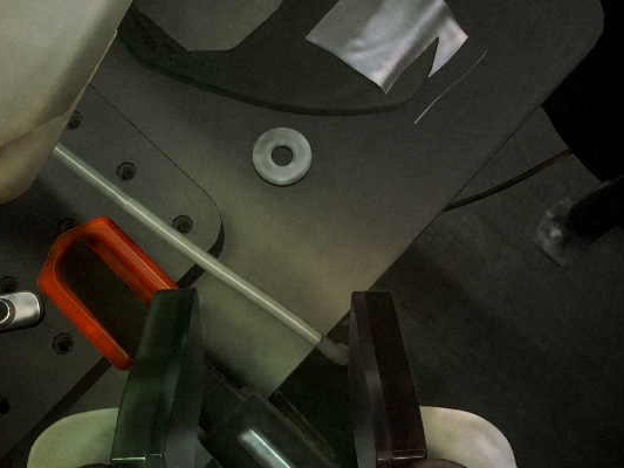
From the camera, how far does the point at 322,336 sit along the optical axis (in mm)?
203

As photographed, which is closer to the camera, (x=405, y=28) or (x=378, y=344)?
(x=378, y=344)

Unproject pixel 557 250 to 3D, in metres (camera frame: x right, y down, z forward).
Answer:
(0.377, 0.026, 1.066)

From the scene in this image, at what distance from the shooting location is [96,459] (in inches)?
3.61

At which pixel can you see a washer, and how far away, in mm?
(296,165), 229 mm

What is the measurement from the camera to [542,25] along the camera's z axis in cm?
24.5

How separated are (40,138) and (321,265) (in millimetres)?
137

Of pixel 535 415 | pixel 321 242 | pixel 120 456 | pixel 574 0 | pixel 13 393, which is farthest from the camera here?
pixel 535 415

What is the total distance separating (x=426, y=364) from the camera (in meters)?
1.055

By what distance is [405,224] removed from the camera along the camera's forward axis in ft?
0.753

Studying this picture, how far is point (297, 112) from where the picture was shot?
0.233m

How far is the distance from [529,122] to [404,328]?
0.400 metres

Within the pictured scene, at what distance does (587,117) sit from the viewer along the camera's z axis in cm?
106.9

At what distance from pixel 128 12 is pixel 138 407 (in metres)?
0.177

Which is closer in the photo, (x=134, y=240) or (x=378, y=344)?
(x=378, y=344)

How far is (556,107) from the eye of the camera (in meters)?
1.117

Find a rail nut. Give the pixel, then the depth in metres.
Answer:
[19,310], 0.206 metres

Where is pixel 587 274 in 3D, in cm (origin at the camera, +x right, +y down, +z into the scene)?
(43.1, 6.3, 109.1)

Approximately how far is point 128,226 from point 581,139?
102.4 centimetres
